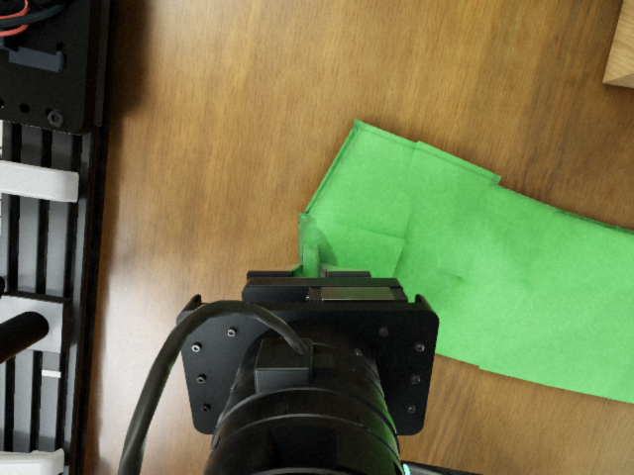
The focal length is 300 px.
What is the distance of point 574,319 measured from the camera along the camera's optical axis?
270mm

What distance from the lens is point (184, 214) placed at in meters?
0.243

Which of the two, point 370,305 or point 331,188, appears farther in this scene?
point 331,188

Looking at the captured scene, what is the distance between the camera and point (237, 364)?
0.403ft

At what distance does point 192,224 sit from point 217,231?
2.0cm

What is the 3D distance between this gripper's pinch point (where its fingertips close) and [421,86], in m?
0.169

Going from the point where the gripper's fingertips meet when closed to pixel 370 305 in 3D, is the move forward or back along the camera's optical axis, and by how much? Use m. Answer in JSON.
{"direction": "back", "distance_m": 0.101}

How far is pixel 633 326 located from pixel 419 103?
28.2 centimetres

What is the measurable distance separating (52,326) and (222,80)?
0.732 ft

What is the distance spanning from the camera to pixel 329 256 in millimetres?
213

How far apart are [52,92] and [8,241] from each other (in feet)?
0.385

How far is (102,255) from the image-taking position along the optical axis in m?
0.246

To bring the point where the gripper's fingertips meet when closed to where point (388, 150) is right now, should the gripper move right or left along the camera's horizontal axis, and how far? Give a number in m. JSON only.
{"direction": "right", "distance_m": 0.056}

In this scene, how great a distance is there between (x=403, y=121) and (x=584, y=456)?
0.388 metres

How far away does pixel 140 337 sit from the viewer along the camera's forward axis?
26.0cm

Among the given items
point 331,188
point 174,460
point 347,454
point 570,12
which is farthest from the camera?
point 174,460

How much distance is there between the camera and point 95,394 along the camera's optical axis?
0.268 m

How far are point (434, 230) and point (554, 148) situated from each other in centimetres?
12.9

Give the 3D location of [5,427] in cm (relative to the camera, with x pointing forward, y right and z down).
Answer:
(24.8, -25.7, 15.6)

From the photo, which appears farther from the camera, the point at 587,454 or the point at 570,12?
the point at 587,454

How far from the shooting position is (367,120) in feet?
0.781

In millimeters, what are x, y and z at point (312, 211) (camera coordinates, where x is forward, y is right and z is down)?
(207, -3, -18)

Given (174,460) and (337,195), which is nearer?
(337,195)

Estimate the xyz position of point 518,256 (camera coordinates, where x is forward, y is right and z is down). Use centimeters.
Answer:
(25.4, 17.0, 1.6)

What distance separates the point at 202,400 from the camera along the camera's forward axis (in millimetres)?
129

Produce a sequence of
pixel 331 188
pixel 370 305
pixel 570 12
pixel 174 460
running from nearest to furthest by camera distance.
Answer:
pixel 370 305, pixel 331 188, pixel 570 12, pixel 174 460

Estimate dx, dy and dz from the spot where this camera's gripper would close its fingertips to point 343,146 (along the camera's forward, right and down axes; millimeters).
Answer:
(5, 23, -94)
